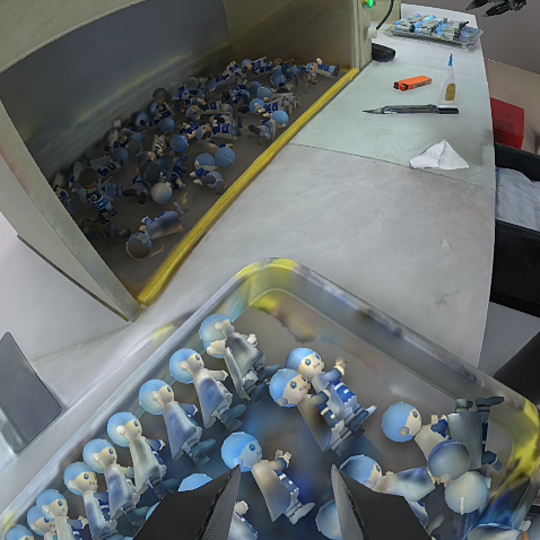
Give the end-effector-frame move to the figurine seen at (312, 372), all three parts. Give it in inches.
0.6 inches right, then 0.6 inches up, then 4.0 inches forward
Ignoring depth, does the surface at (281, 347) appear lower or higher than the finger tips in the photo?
higher
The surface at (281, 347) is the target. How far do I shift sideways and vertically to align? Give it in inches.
0.2 inches left, then 1.1 inches up
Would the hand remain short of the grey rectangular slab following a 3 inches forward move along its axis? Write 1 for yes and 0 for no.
1
